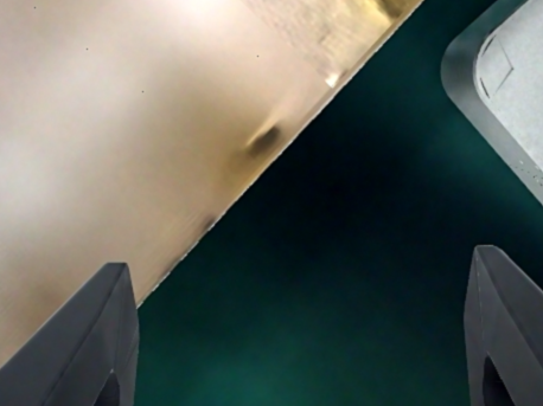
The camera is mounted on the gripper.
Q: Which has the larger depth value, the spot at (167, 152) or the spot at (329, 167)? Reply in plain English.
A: It would be the spot at (329, 167).
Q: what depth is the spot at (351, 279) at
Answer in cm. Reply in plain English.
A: I'd say 113.5 centimetres.
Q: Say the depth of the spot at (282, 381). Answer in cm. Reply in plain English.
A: It's about 115.5 centimetres away.
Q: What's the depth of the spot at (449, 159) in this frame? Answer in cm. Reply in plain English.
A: Roughly 111.1 centimetres.
